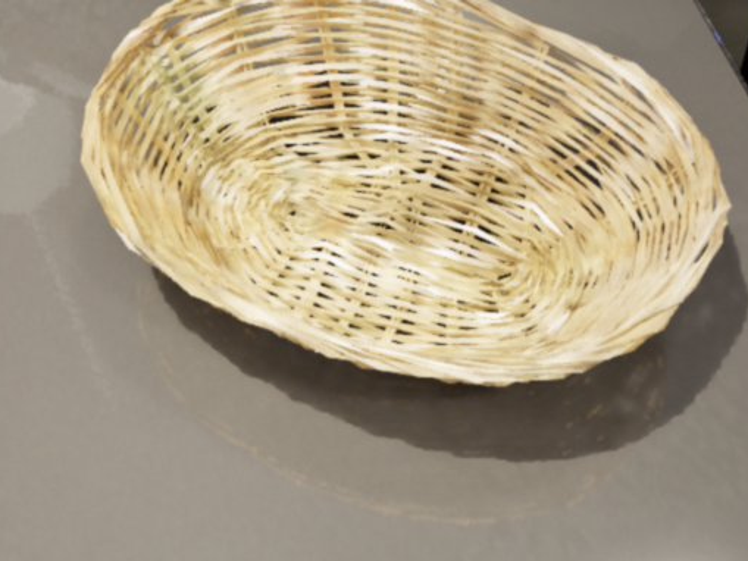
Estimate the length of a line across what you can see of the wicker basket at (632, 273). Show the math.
True span: about 21.1 cm
Opposite edges: (95, 193), (725, 193)
Span in the image = 725 - 95 = 630 px
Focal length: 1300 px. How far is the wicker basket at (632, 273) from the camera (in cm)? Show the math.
Distance from the camera = focal length * true span / span in the image = 1300 * 21.1 / 630 = 43.5 cm
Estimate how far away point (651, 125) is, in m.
0.459
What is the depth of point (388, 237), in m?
0.494
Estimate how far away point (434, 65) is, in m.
0.501
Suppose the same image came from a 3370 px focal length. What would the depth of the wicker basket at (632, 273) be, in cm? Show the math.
Distance from the camera = focal length * true span / span in the image = 3370 * 21.1 / 630 = 112.9 cm
